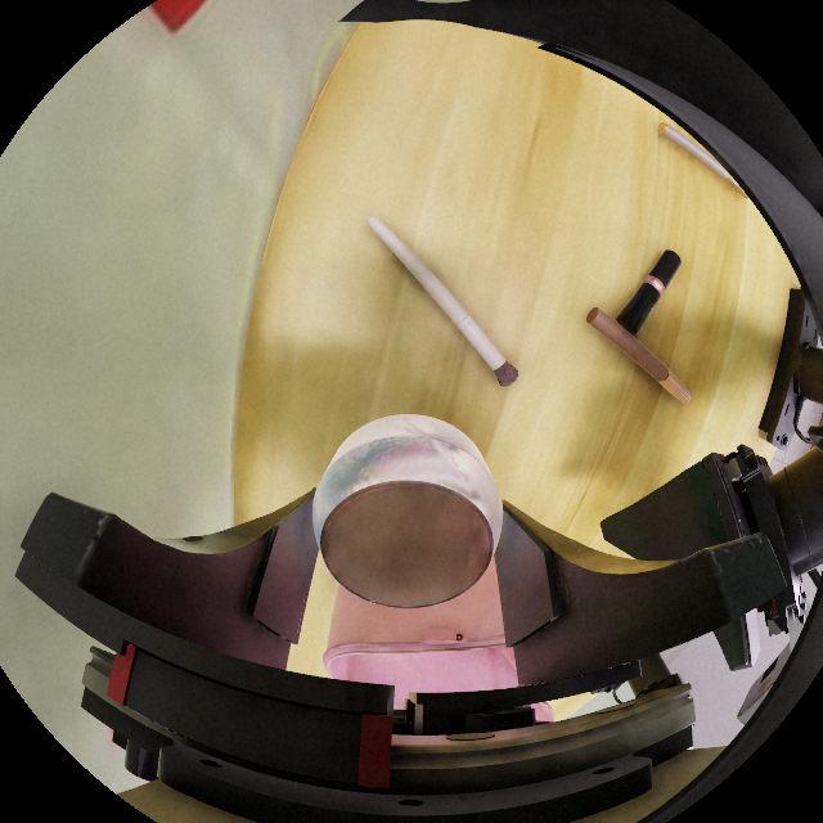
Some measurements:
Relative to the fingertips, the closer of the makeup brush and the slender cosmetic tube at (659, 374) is the makeup brush.
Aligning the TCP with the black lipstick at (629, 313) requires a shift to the right.
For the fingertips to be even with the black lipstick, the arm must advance 115 mm.
